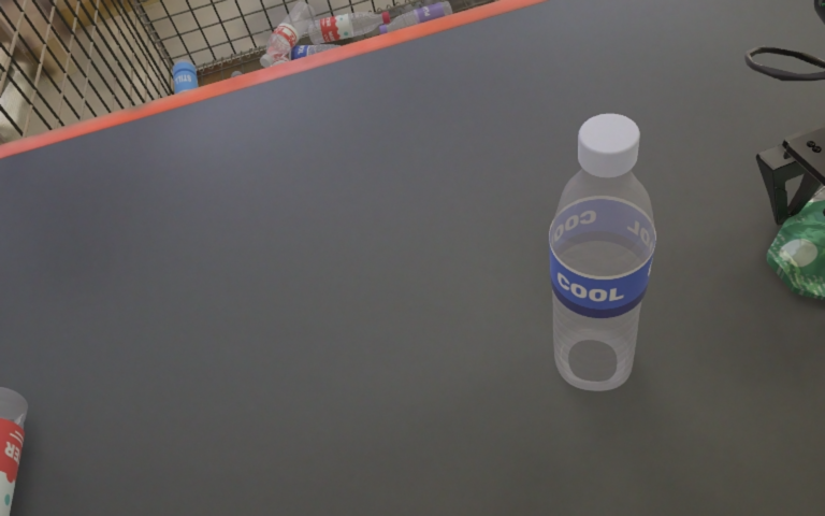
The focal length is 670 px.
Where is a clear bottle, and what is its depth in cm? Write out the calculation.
Location: (601, 238)
Edge pixels: (550, 252), (654, 252)
Span in pixels = 654 - 550 = 104 px
Physical span ≈ 6.0 cm
Distance = focal length × physical span / span in pixels = 670 × 6.0 / 104 = 38.7 cm
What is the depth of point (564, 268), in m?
0.396
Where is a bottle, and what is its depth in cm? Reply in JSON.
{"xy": [277, 40], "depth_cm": 171.5}
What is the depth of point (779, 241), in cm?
54.7
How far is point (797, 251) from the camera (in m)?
0.533
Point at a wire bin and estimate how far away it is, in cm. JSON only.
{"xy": [252, 59], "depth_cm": 187.4}
